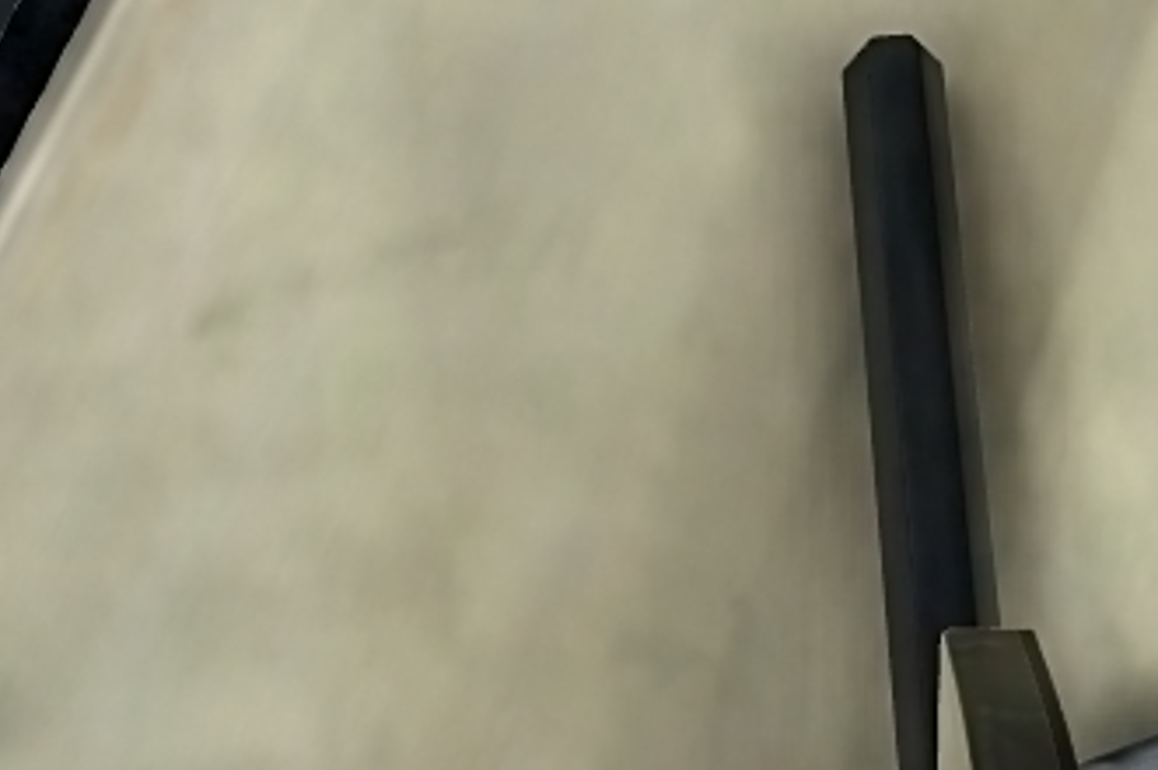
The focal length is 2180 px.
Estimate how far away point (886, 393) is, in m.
0.217
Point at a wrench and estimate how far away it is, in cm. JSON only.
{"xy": [918, 498], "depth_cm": 21.1}
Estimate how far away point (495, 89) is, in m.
0.236
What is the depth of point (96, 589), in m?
0.216
